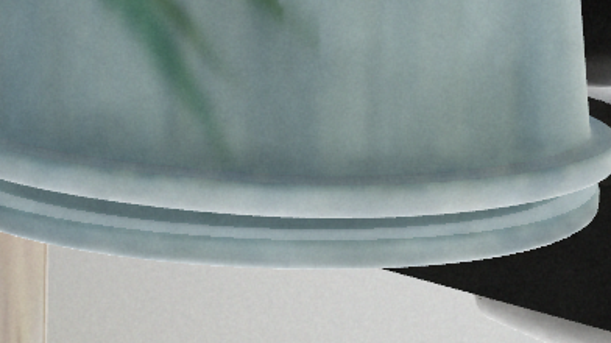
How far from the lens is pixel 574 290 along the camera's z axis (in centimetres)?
23.5

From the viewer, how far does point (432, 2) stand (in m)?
0.115

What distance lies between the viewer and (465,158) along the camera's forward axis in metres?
0.118

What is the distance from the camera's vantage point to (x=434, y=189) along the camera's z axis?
0.373 feet

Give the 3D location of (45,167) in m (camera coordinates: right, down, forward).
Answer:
(-0.023, 0.000, 0.116)

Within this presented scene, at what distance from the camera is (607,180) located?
250 millimetres

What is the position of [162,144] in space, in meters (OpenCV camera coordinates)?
(-0.013, -0.002, 0.115)

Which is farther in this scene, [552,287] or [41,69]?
[552,287]

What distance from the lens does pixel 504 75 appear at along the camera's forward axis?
0.120 m

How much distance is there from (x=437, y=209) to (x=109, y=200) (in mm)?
29

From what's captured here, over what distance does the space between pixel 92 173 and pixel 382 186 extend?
25 millimetres

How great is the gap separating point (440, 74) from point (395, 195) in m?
0.012

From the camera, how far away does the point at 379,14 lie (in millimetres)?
113

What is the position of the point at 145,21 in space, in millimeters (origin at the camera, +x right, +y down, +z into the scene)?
(-14, -13, 113)

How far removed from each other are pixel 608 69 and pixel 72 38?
0.385 ft

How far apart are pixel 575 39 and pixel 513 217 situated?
21 mm

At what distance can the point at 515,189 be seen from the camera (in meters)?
0.118

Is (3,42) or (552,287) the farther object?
(552,287)

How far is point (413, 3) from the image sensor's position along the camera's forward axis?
0.114 m
